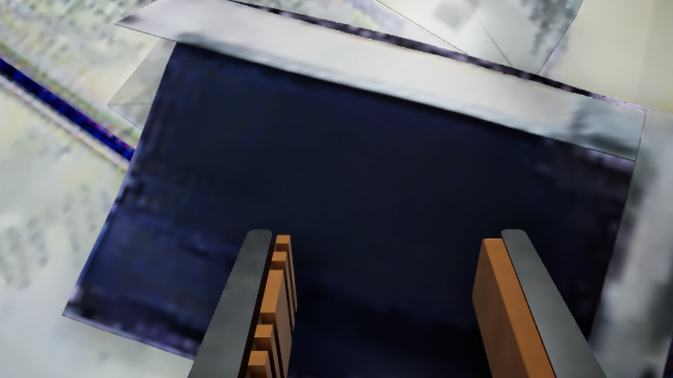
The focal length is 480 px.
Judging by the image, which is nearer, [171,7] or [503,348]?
[503,348]

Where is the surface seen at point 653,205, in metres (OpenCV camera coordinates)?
(0.059, 0.003, 0.087)

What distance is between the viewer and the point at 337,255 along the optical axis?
0.296 ft

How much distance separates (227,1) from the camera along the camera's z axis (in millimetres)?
100

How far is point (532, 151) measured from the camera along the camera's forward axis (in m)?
0.091

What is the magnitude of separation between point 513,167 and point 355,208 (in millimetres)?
31

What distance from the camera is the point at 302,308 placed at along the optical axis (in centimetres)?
8.9

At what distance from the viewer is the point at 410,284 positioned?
88 mm

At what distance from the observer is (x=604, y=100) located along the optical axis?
9.1 cm

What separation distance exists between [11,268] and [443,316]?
8.4 centimetres

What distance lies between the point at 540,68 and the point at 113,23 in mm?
92

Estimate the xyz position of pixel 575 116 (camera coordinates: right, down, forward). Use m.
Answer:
(0.046, -0.014, 0.091)

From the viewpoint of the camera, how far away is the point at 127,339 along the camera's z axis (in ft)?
0.307

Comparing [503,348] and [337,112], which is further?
[337,112]

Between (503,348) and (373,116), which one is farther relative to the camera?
(373,116)

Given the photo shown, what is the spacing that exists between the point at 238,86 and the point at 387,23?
34 millimetres

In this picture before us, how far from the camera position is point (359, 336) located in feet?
0.286

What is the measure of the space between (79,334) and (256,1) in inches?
3.01

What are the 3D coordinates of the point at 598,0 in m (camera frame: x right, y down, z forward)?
(0.056, -0.041, 0.100)

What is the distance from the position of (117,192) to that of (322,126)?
0.044m

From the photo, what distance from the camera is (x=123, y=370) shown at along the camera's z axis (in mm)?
92
